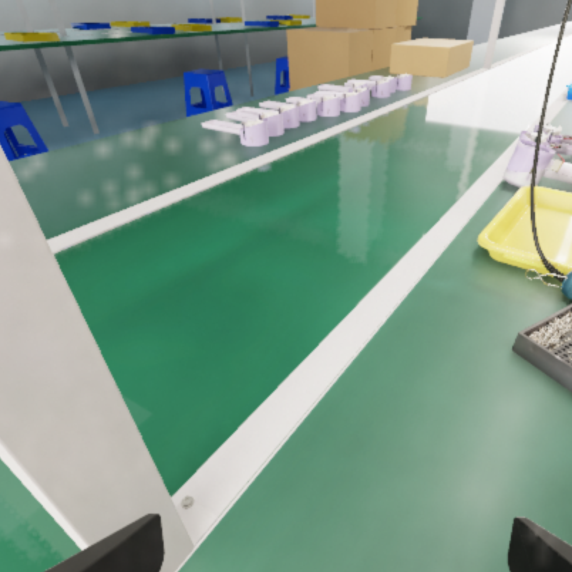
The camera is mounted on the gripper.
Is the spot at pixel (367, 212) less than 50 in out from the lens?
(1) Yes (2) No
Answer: 1
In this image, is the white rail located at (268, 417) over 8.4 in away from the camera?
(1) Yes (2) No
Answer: 1
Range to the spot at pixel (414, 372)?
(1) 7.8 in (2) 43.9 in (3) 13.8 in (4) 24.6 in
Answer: 3
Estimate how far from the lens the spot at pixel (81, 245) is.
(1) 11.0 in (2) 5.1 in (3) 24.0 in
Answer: 3
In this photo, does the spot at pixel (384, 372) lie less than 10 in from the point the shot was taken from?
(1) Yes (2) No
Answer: 2
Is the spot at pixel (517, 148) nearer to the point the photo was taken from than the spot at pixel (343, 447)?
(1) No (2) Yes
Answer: 1
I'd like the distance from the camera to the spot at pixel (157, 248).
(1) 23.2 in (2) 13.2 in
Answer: 1
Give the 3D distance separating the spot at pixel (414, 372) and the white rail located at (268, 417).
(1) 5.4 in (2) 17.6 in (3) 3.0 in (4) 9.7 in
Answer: 1
